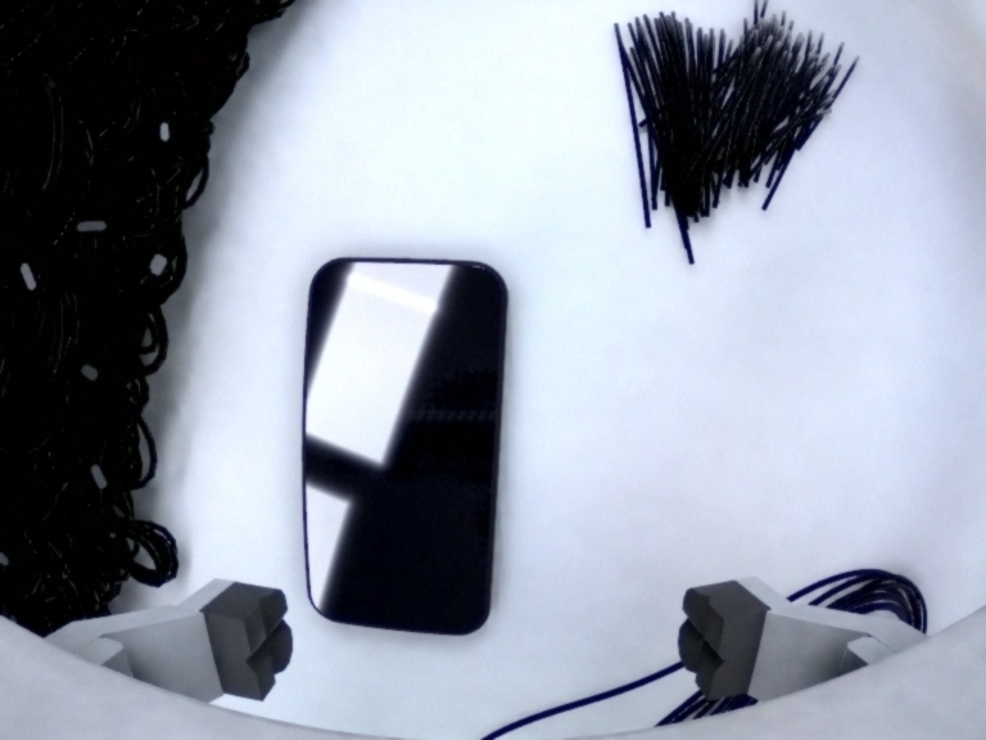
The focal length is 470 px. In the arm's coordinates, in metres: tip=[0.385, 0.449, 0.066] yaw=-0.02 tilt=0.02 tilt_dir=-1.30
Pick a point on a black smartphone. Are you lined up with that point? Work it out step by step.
Black smartphone: at (385, 373)
Going straight down, the gripper lands at: (484, 512)
Gap right in the image ≈ -0.034 m
Gap up in the image ≈ 0.048 m
Image right, in the arm's axes = (cos(yaw), sin(yaw)) = (cos(-0.02), sin(-0.02)) = (1.000, -0.020)
Image up, in the arm's axes = (-sin(yaw), cos(yaw)) = (0.020, 1.000)
Move = gap right · image right + gap up · image up = -0.034 · (1.000, -0.020) + 0.048 · (0.020, 1.000) = (-0.033, 0.049) m
Goal = tip + move = (0.385, 0.449) + (-0.033, 0.049) = (0.352, 0.498) m
Distance to move = √((-0.033)² + 0.049²) = 0.059 m
Lined up (within 0.02 m)? 0.059 ≥ 0.02, so no
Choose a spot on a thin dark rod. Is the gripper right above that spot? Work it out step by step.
Thin dark rod: at (633, 117)
Going straight down, the gripper lands at: (484, 512)
Gap right in the image ≈ 0.061 m
Gap up in the image ≈ 0.151 m
Image right, in the arm's axes = (cos(yaw), sin(yaw)) = (cos(-0.02), sin(-0.02)) = (1.000, -0.020)
Image up, in the arm's axes = (-sin(yaw), cos(yaw)) = (0.020, 1.000)
Move = gap right · image right + gap up · image up = 0.061 · (1.000, -0.020) + 0.151 · (0.020, 1.000) = (0.064, 0.150) m
Goal = tip + move = (0.385, 0.449) + (0.064, 0.150) = (0.449, 0.599) m
Distance to move = √(0.064² + 0.150²) = 0.163 m
Lined up (within 0.02 m)? 0.163 ≥ 0.02, so no
